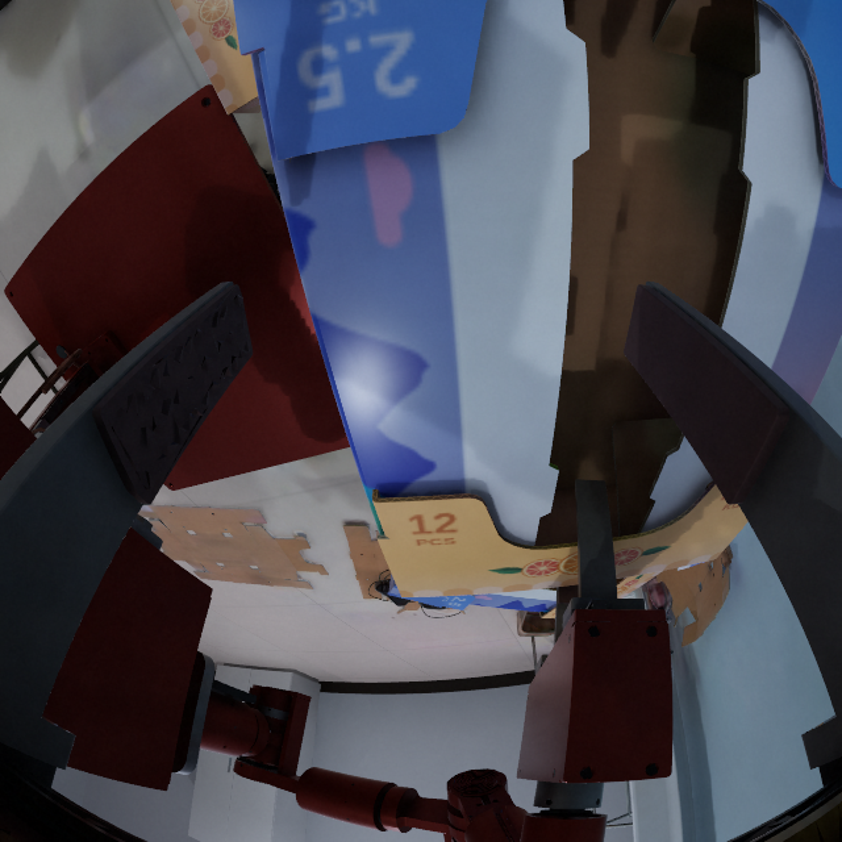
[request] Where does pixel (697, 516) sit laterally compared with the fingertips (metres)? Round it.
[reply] Right 0.16 metres.
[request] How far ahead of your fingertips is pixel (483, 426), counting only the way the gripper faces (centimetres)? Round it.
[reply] 5 centimetres.
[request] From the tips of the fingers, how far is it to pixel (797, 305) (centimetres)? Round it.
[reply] 16 centimetres.
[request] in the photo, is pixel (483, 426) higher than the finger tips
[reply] No.
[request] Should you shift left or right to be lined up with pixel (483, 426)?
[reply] Right.
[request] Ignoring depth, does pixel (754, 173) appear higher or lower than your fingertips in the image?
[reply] Higher.
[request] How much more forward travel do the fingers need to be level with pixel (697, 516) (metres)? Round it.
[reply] 0.05 metres.
